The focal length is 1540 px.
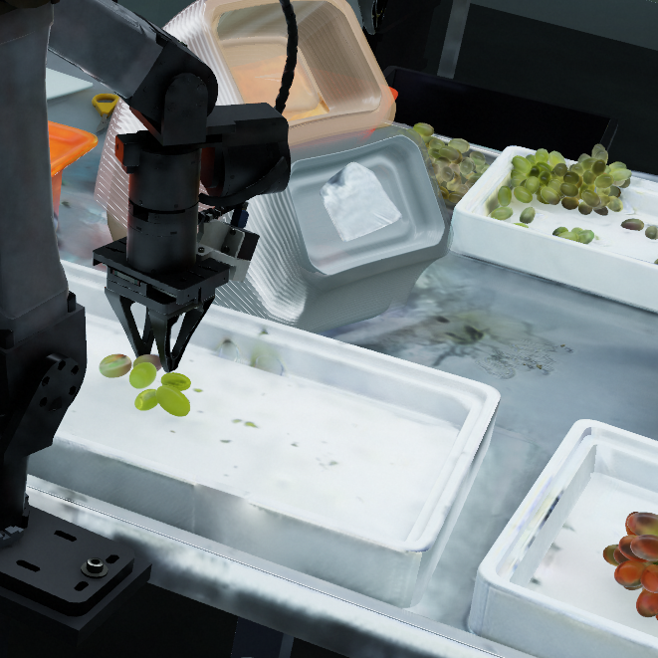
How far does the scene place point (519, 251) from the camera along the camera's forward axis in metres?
1.71

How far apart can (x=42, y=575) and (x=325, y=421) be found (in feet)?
1.48

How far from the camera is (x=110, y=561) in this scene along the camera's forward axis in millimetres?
919

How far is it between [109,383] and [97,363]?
0.04 meters

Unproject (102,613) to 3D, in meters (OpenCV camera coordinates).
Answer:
(-0.132, 0.165, 0.886)

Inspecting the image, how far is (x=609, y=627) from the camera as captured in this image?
3.400ft

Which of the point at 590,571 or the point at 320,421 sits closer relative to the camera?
the point at 590,571

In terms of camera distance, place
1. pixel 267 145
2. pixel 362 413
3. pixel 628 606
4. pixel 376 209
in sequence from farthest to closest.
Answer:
pixel 376 209, pixel 362 413, pixel 267 145, pixel 628 606

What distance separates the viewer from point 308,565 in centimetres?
109.8

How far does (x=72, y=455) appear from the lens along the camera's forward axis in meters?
1.12

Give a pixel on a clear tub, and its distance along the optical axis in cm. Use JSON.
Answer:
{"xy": [324, 4], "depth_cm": 148.9}

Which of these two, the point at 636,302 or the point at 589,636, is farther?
the point at 636,302

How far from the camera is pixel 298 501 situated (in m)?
1.18

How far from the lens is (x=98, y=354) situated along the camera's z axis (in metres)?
1.33

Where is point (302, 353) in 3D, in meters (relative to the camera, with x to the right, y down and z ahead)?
(-0.024, 0.022, 1.353)

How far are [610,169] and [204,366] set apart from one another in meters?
0.75

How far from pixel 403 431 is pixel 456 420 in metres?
0.05

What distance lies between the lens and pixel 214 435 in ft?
4.08
